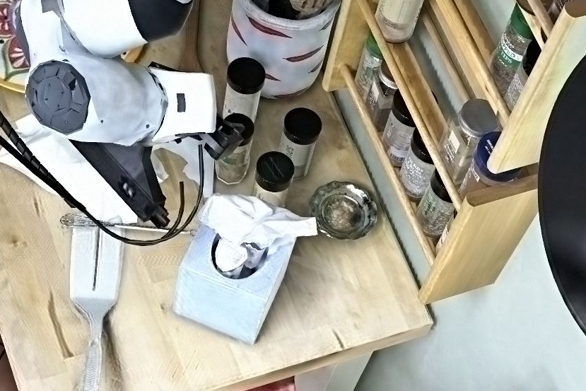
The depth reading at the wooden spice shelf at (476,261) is 137 cm.
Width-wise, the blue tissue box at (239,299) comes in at 13 cm.
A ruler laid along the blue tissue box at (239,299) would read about 18 cm.
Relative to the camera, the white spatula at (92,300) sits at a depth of 154 cm.
